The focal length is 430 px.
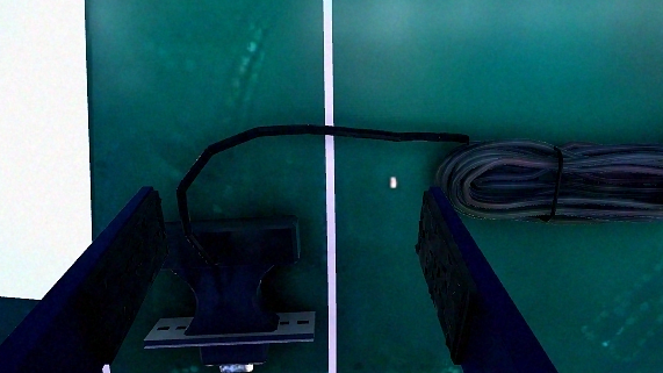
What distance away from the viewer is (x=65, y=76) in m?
0.201

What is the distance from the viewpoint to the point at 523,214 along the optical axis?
20.2cm

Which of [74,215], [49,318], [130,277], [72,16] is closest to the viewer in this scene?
[49,318]

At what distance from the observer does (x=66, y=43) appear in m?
0.197

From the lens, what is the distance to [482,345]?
0.099 m

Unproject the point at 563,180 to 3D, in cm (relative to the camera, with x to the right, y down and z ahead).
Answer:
(10.9, -0.3, 20.7)

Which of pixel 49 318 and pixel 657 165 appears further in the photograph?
pixel 657 165

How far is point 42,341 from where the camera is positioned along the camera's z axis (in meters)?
0.087

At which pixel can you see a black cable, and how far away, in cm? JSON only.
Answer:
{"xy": [307, 128], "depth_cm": 17.4}

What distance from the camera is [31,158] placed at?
0.690 feet

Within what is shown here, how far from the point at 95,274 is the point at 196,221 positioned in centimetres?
11.3

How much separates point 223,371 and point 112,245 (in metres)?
0.134

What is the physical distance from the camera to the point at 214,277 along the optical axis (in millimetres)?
208

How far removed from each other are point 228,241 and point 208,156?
0.165 ft

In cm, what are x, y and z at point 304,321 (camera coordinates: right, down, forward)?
(-1.4, 6.9, 22.3)

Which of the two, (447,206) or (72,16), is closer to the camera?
(447,206)

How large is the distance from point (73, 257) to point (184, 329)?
0.228ft

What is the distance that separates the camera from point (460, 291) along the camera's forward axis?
106 millimetres
